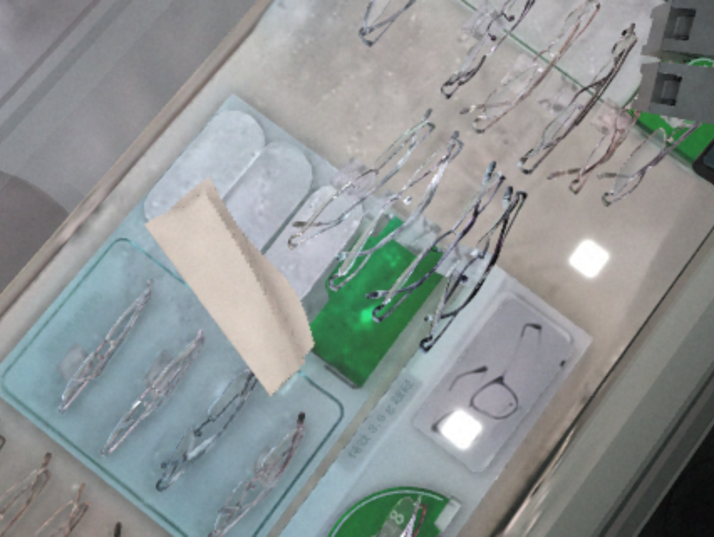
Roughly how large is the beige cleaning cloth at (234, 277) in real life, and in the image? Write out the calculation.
True size ≈ 14.7 cm
Edges: (178, 201), (299, 366)
Size in the image = √((299 - 178)² + (366 - 201)²) = 205 px
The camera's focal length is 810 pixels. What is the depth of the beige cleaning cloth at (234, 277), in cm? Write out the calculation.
Distance = focal length × true size / size in the image = 810 × 14.7 / 205 = 58.1 cm
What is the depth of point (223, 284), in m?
0.557
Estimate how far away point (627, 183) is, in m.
0.586
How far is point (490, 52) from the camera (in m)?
0.595
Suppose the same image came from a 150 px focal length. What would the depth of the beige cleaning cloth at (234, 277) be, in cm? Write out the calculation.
Distance = focal length × true size / size in the image = 150 × 14.7 / 205 = 10.8 cm
